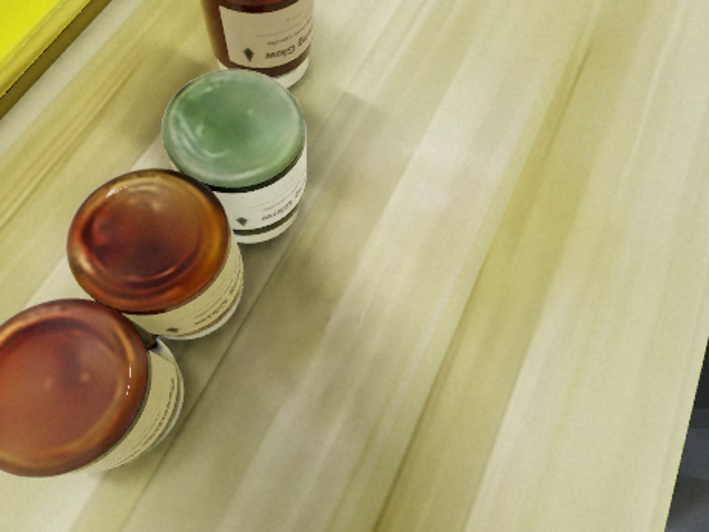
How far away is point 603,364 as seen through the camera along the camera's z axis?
0.789 ft

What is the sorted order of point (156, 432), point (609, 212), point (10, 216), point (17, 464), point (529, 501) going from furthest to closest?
point (609, 212) → point (10, 216) → point (529, 501) → point (156, 432) → point (17, 464)

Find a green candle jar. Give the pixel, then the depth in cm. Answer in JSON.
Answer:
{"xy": [233, 138], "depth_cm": 19.1}

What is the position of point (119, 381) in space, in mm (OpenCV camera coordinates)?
(-82, 41, 151)

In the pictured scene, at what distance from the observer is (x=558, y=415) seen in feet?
0.75

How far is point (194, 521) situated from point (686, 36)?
439 mm

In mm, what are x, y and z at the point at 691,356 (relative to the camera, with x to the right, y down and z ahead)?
(182, 50, 247)

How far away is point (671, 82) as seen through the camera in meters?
0.32

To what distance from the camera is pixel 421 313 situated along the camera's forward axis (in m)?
0.24

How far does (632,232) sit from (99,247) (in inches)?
11.12

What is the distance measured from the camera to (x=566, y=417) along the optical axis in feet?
0.75

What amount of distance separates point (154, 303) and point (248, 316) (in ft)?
0.23

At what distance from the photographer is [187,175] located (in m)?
0.18

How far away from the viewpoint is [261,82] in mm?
201

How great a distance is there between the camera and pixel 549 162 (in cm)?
28.3

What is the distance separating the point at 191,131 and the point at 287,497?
0.554 feet

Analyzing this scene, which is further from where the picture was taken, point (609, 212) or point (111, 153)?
point (609, 212)

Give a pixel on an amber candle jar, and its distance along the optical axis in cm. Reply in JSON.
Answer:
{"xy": [156, 270], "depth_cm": 16.7}
